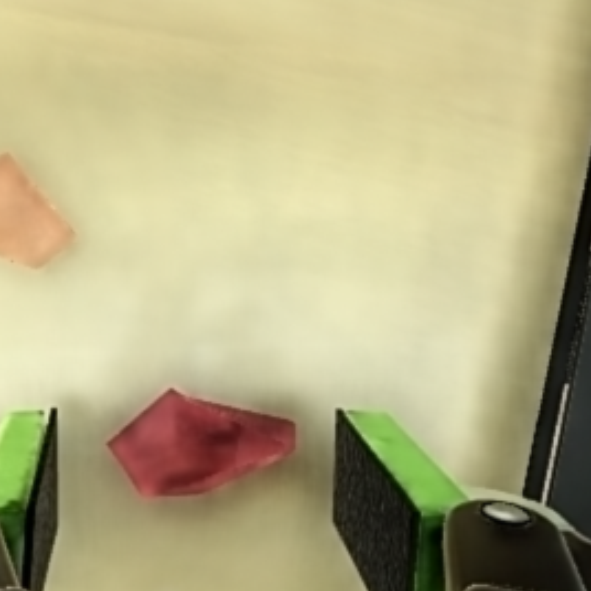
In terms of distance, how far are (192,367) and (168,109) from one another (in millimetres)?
54

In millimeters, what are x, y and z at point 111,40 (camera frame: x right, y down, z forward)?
(-39, -54, 158)

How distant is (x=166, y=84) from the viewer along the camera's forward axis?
160 mm

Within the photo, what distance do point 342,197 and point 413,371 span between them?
0.126 ft

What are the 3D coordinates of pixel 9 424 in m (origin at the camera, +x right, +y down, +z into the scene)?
(-0.045, 0.020, 0.116)

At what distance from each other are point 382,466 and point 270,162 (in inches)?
2.96

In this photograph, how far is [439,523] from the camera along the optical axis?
9.8cm

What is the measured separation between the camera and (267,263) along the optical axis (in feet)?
0.53

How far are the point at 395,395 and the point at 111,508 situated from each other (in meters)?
0.06

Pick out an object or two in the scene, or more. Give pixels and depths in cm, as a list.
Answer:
- peach paper scrap [20, 223]: 15.1 cm
- red paper scrap [197, 459]: 15.3 cm

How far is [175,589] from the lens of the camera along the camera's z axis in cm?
15.2

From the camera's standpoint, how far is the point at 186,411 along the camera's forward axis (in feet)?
0.50

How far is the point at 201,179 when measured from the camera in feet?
0.52

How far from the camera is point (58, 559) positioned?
148mm

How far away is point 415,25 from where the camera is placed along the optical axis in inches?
6.75
